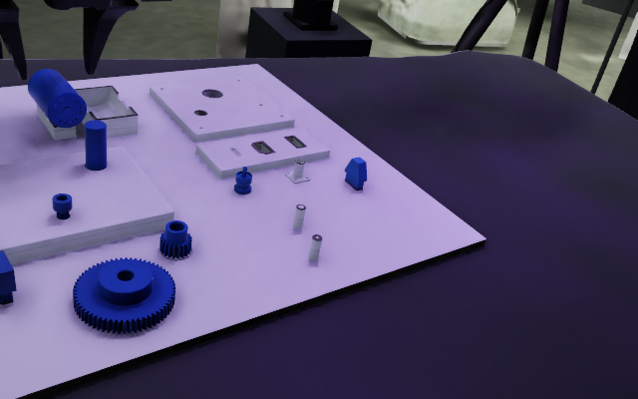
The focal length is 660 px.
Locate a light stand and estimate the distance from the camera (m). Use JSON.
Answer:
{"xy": [558, 19], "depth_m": 1.054}

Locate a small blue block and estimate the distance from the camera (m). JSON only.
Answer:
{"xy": [357, 166], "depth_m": 0.576}

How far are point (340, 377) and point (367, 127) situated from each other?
0.365 m

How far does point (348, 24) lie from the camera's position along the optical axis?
1.024 meters

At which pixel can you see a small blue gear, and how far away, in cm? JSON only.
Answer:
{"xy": [169, 242], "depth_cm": 46.3}

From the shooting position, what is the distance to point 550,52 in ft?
3.526

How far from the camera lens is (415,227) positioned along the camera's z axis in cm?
55.0

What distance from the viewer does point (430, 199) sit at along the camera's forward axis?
0.593 m

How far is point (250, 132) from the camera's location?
642 mm

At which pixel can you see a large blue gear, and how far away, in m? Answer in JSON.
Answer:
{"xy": [142, 297], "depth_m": 0.409}

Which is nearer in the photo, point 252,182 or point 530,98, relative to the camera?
point 252,182

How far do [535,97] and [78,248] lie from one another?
2.120 ft

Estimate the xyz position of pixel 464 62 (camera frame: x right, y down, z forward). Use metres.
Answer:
(0.210, -0.198, 0.952)

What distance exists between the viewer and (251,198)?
21.58 inches

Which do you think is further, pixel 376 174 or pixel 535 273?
pixel 376 174

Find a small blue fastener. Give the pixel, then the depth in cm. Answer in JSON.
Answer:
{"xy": [60, 204], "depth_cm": 45.2}

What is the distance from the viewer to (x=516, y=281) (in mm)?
521

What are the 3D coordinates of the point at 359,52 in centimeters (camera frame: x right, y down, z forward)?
(6.0, -21.9, 98.0)

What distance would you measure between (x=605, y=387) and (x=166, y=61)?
1.935 ft

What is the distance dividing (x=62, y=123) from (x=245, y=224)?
0.190 metres

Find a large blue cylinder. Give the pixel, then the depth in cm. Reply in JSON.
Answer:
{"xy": [54, 94], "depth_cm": 55.2}

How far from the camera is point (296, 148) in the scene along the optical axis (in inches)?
24.27

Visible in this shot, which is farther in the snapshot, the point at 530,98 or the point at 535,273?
the point at 530,98
